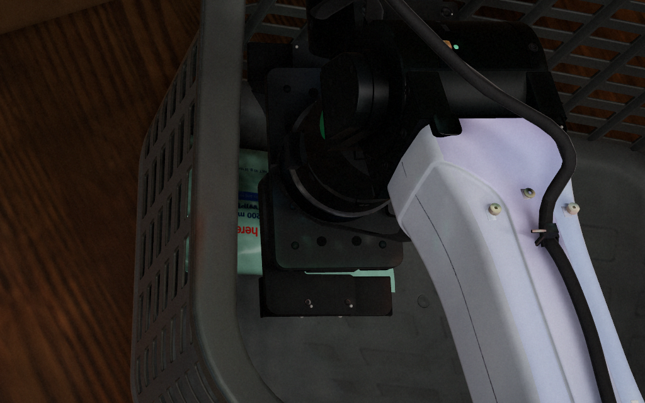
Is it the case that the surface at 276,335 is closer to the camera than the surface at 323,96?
no
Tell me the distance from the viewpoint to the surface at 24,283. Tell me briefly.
Roughly 1068 mm.
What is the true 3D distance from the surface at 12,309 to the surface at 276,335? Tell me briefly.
They're about 148 mm apart.
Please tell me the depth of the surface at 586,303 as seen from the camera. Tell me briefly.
715 mm from the camera.
